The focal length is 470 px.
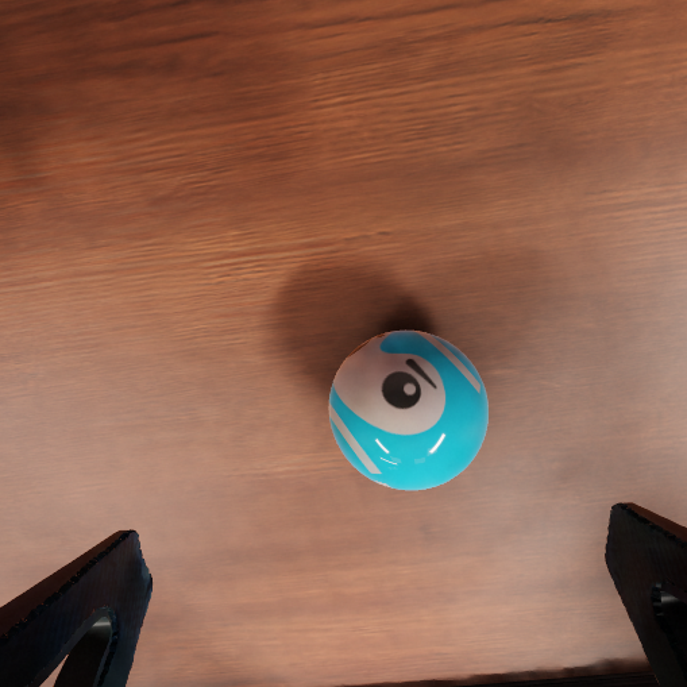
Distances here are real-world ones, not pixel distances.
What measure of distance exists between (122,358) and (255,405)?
0.063m

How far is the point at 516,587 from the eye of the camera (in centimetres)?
24.3

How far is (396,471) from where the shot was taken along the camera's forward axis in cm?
15.7

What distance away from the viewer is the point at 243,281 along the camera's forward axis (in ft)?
0.636

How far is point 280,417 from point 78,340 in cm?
9.5

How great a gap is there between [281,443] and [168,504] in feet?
0.220

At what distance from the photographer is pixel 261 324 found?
200 millimetres

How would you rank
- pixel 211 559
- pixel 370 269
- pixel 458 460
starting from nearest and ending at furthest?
1. pixel 458 460
2. pixel 370 269
3. pixel 211 559

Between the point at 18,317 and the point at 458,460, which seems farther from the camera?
the point at 18,317

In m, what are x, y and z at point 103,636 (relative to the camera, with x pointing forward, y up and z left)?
(0.081, -0.050, 0.041)

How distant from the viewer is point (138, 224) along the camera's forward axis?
0.614 feet

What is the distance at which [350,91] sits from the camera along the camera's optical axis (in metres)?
0.169

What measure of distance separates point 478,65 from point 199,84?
0.339 feet

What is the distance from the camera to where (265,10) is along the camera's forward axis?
0.529ft

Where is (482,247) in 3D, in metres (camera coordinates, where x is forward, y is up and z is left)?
(0.187, 0.039, -0.056)

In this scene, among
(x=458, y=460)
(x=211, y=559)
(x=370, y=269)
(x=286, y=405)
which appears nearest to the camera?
(x=458, y=460)

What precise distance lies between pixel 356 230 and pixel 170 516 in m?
0.167

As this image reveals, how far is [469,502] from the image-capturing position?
22.7 cm

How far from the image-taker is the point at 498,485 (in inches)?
8.79

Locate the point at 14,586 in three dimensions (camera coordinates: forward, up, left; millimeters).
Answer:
(251, -129, 175)

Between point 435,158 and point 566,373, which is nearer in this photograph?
point 435,158

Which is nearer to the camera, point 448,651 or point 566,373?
point 566,373

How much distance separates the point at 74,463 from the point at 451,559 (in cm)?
19.0
